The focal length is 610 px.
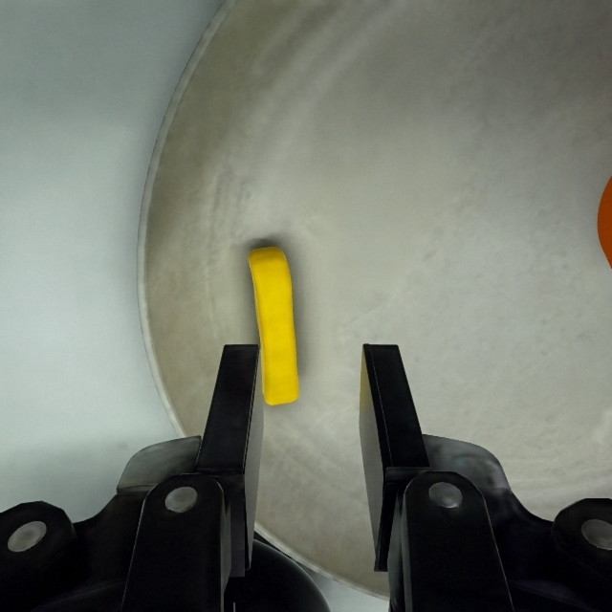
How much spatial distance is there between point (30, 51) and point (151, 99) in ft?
0.116

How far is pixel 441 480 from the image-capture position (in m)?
0.083

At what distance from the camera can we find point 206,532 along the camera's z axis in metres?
0.075

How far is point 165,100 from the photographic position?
0.179m

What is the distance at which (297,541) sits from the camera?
21.4 centimetres

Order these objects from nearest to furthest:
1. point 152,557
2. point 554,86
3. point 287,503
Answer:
point 152,557 → point 554,86 → point 287,503

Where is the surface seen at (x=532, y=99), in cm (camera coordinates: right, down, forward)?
(6.4, -5.8, 17.3)

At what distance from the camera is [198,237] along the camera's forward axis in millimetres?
182

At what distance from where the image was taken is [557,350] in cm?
20.9

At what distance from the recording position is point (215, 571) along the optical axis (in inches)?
2.76

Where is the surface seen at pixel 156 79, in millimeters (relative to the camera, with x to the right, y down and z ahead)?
(-43, -65, 176)

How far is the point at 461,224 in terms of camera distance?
0.189 metres

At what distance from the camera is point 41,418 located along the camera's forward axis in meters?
0.231

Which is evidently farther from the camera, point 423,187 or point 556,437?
point 556,437

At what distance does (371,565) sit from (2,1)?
0.710 ft

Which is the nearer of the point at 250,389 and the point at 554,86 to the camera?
the point at 250,389

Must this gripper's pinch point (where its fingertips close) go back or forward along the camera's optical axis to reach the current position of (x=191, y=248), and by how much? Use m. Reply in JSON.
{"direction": "forward", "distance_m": 0.056}

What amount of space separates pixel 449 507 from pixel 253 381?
43mm

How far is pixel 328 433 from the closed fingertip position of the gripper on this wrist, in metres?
0.106

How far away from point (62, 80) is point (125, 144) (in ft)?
0.079

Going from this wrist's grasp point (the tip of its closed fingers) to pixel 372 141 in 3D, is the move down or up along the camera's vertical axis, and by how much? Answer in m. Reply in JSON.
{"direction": "up", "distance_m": 0.065}

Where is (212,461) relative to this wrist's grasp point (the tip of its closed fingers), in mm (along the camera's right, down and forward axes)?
(-14, 6, -36)

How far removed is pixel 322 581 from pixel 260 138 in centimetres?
19.6

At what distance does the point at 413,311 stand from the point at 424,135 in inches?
2.25

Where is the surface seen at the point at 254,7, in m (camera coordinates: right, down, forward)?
(-0.012, -0.070, 0.143)

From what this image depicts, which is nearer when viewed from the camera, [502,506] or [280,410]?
[502,506]

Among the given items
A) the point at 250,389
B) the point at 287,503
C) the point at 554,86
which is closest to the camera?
the point at 250,389
